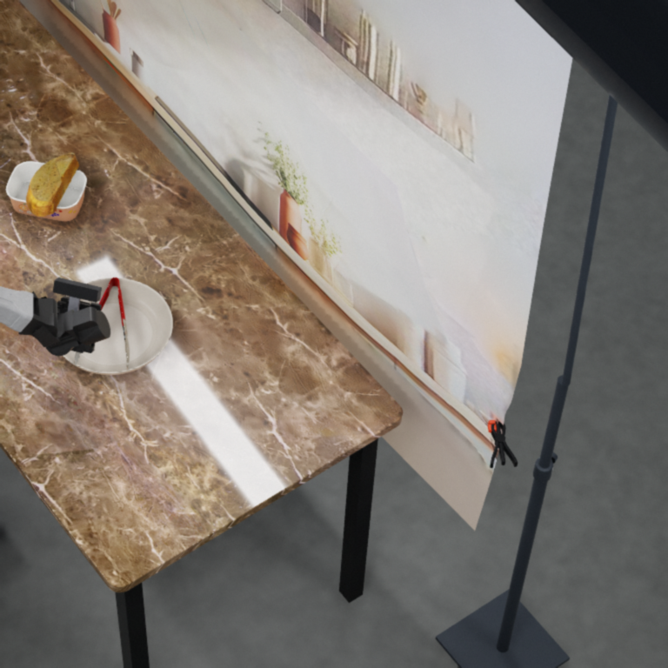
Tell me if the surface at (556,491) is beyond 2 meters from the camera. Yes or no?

yes

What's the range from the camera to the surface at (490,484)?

4.49 meters

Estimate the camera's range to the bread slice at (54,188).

3.94 meters

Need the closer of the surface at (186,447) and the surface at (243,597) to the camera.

the surface at (186,447)

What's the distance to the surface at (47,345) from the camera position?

3.50 meters

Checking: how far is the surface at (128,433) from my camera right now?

3.65 meters

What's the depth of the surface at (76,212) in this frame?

3.98 meters

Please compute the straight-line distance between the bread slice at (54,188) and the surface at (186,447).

0.69 meters

